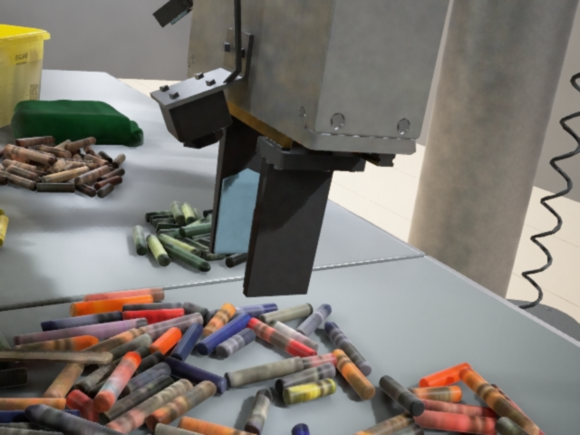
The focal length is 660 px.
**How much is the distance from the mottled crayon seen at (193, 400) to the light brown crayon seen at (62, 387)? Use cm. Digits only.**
5.9

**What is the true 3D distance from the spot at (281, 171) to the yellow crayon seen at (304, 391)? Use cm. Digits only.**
11.4

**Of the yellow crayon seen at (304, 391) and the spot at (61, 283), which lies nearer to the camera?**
yellow crayon seen at (304, 391)

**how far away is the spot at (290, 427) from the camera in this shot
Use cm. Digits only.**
30.1

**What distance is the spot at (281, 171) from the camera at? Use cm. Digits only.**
26.8

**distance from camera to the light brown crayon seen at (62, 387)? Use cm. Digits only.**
29.7

